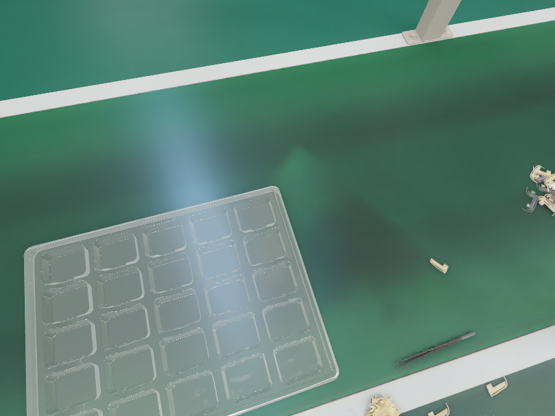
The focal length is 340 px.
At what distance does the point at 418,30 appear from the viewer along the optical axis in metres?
0.725

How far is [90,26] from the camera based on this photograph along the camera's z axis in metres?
0.717

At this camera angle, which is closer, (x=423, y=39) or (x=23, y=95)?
(x=23, y=95)

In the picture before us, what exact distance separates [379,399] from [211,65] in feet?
2.147

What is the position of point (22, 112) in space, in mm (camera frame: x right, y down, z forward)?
(-463, -174, 627)

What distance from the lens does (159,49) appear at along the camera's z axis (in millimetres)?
698

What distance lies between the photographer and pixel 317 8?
0.760 m

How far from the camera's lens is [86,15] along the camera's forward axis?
730 millimetres

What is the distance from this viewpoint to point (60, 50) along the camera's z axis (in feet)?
2.263

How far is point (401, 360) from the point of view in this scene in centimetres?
47.5

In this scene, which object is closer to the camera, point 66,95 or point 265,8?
point 66,95

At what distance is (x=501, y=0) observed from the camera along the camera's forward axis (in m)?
0.791

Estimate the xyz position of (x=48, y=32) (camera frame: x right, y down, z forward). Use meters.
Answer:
(-0.470, -0.361, 0.707)

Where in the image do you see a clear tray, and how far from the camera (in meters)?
(116, 339), 0.483 meters

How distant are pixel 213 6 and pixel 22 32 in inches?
15.47

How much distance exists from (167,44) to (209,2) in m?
0.153

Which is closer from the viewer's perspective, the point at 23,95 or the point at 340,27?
the point at 23,95

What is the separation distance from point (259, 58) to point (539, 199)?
0.593 m
